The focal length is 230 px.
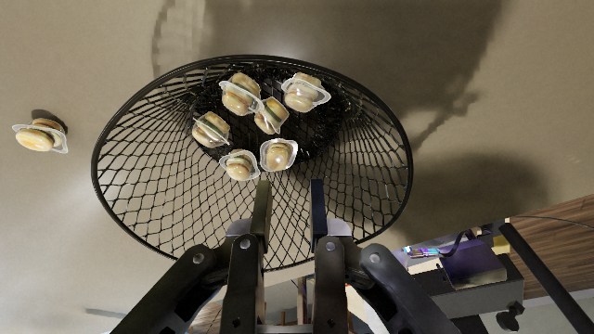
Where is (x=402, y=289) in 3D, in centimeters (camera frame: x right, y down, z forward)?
(4.0, 4.7, 8.8)

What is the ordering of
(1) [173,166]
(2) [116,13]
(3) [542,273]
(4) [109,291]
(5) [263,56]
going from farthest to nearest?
(3) [542,273]
(4) [109,291]
(1) [173,166]
(2) [116,13]
(5) [263,56]

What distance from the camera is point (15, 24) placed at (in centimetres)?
17.5

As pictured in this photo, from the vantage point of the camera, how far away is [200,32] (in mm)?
179

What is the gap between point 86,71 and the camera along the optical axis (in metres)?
0.20

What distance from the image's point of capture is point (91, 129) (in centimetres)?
23.6

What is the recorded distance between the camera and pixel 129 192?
11.77 inches

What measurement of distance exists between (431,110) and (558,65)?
0.336ft

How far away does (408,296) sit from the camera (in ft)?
0.28

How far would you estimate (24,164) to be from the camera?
26.7cm

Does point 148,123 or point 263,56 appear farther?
point 148,123

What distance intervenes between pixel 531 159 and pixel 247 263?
0.34m

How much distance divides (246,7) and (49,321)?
975 millimetres

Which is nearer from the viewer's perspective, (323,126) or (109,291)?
(323,126)

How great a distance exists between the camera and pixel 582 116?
23.1 cm

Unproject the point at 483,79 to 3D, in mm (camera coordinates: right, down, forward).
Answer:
(166, -78, 205)

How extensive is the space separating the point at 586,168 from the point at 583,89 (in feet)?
0.42
